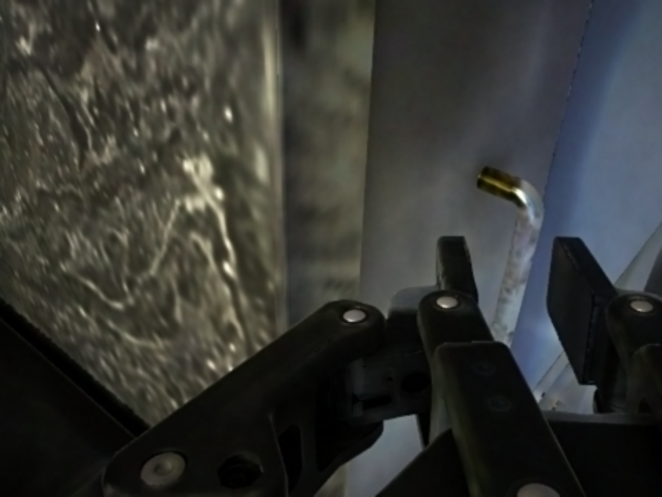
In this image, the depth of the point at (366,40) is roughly 166 millimetres.
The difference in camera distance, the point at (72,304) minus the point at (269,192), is 138 millimetres.
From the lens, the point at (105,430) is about 300 millimetres away.
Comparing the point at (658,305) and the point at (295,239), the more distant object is the point at (295,239).
